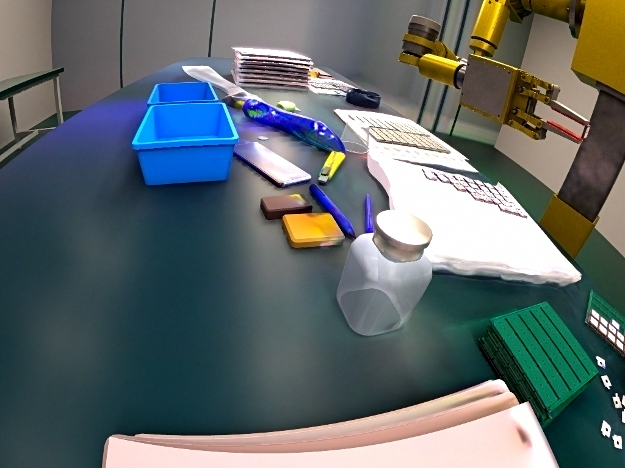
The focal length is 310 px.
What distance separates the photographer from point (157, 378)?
0.21 metres

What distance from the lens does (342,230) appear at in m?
0.41

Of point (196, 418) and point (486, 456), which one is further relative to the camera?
point (196, 418)

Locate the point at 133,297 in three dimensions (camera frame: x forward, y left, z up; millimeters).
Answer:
(270, 179, -64)

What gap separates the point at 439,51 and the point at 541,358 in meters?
0.61

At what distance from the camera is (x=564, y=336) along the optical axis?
26.2 cm

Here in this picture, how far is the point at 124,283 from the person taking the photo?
28.2 centimetres

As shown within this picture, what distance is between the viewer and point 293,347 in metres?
0.26

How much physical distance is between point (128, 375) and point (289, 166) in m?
0.42

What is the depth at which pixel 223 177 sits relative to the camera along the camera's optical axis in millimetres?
481

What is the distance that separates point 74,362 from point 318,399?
21.4cm

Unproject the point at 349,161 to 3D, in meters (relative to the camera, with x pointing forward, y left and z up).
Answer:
(0.635, -0.077, 0.153)

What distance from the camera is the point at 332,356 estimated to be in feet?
0.85

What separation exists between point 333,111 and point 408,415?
97.3cm

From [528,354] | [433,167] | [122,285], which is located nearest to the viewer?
[528,354]

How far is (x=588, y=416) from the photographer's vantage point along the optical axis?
205mm

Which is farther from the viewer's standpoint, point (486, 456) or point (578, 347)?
point (578, 347)
